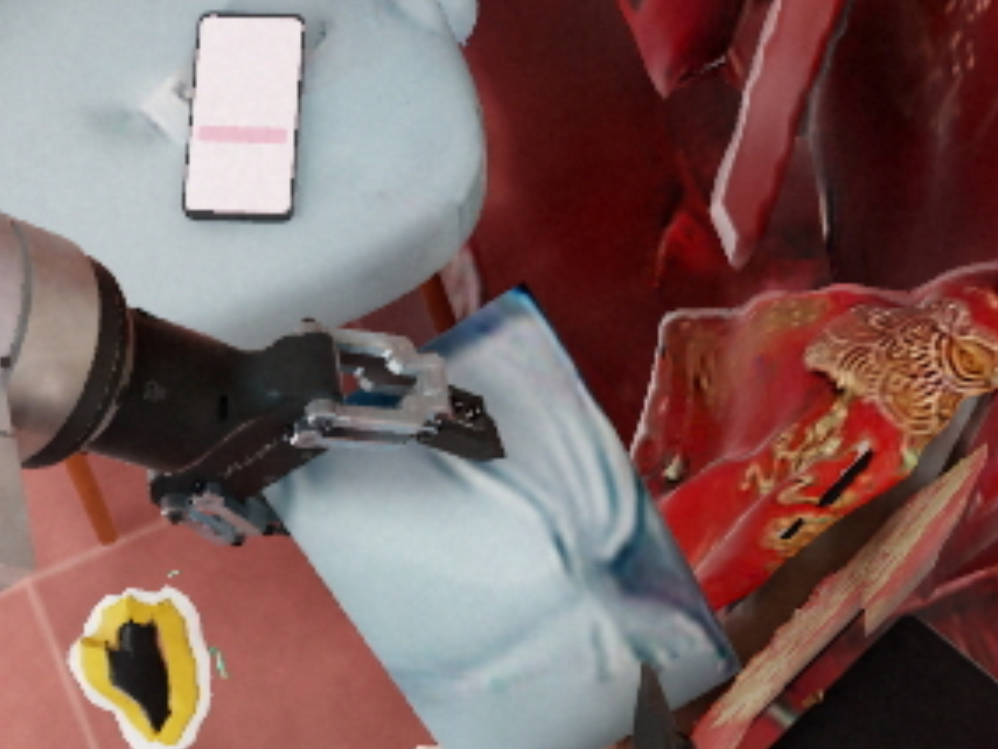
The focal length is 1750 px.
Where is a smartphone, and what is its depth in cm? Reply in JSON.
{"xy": [225, 183], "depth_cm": 135.5}
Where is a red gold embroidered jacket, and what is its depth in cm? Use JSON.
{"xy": [789, 369], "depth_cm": 92.9}
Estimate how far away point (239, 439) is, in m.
0.59
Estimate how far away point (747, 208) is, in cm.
126.1
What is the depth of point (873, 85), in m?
1.03
